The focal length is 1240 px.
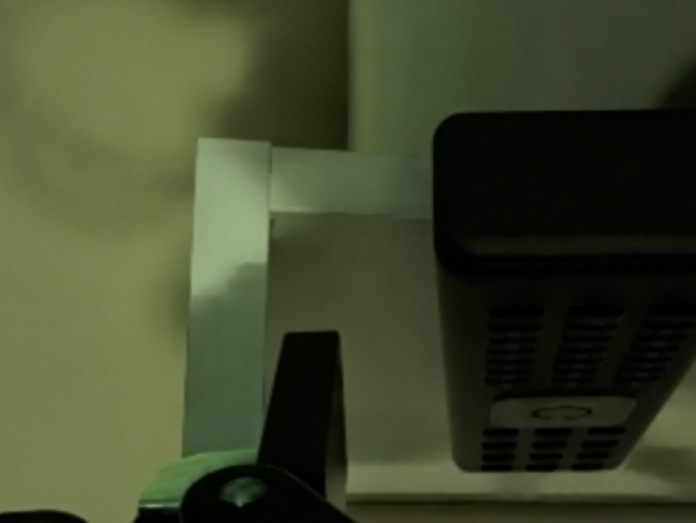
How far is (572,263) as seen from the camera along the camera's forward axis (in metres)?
0.17

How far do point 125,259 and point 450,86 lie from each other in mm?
291

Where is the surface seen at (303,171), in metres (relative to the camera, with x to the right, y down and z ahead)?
(-0.008, -0.016, 0.223)

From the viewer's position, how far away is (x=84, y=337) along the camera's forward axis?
0.62m

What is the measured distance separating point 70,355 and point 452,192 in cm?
47.1

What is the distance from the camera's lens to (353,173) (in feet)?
0.74

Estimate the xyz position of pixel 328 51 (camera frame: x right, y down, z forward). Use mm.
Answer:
(-10, -114, 688)

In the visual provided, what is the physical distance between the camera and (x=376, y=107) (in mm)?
563

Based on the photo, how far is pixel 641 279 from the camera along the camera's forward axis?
0.584 feet

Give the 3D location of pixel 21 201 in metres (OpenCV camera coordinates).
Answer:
(-0.162, -0.029, 0.641)

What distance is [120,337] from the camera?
0.63m

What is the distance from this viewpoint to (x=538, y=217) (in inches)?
6.93

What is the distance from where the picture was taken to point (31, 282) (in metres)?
0.63

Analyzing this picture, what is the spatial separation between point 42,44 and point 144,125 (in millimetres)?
67

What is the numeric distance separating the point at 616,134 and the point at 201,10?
53.4cm

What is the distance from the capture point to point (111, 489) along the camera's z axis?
23.80 inches
